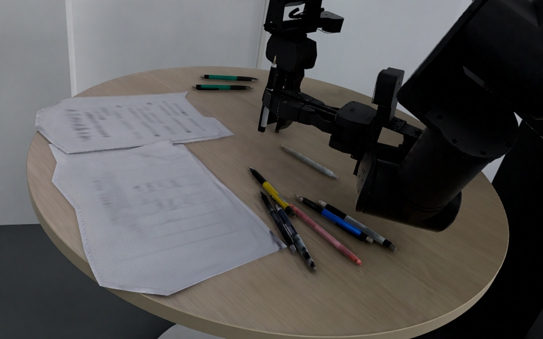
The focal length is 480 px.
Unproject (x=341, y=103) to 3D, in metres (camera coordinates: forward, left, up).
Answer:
(1.178, -0.171, 0.161)

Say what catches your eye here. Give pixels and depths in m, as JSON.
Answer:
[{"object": "pink pen", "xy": [357, 260], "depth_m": 0.678}, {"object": "black pen", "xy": [277, 220], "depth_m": 0.722}, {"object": "printed sheet", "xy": [65, 126], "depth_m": 0.858}, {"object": "yellow pen", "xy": [280, 202], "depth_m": 0.765}, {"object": "blue pen", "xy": [340, 222], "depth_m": 0.745}, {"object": "dark pen", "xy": [292, 229], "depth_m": 0.706}]

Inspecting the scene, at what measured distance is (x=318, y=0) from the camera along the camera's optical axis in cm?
86.9

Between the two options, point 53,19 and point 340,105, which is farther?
point 53,19

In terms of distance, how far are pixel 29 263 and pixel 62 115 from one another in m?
0.892

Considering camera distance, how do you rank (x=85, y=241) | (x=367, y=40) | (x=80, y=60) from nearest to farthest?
(x=85, y=241)
(x=80, y=60)
(x=367, y=40)

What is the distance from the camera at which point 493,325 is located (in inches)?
46.01

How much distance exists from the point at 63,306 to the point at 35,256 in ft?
0.832

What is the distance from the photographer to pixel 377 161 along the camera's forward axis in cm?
63.9

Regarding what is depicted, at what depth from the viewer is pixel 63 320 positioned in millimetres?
1411

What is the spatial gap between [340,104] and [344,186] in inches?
14.55

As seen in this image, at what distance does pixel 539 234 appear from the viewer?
1.021 m

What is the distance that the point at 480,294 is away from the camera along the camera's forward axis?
682mm

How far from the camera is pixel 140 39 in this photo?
1645mm

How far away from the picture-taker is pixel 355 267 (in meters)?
0.675

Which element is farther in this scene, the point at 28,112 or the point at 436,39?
the point at 436,39

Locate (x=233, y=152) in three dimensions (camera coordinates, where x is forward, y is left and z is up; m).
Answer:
(0.891, 0.070, 0.032)

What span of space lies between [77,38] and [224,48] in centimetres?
49.3
